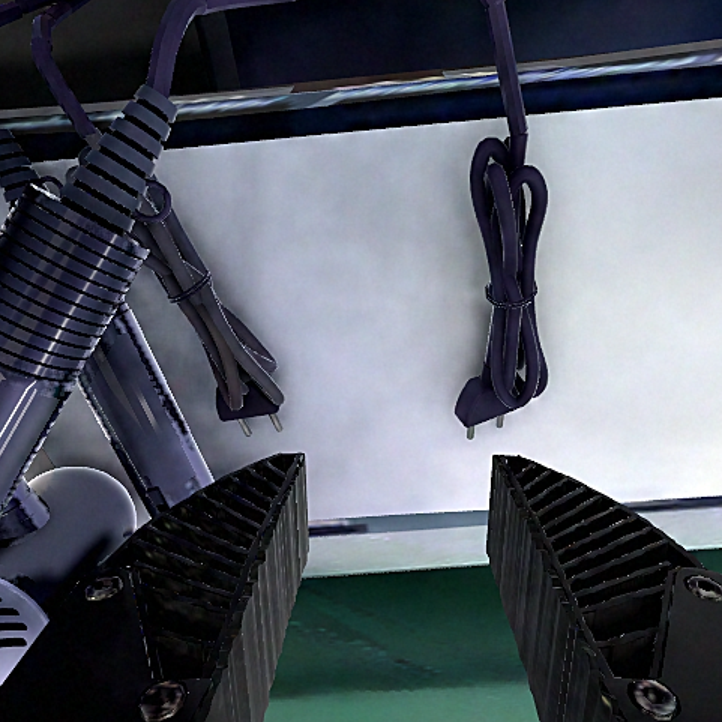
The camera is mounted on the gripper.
Operator: Which is at a greater distance from the camera, the point at x=68, y=530 or the bundled power cord at x=186, y=270?
Robot: The point at x=68, y=530
Operator: Are the camera and the point at x=135, y=36 separated by more than 29cm? Return a boolean.
Robot: True
Operator: camera distance: the point at x=721, y=692 less than the point at x=548, y=279? Return a boolean.
Robot: True
Operator: The point at x=503, y=635 or the point at x=146, y=140: which one is nearer the camera?
Robot: The point at x=146, y=140
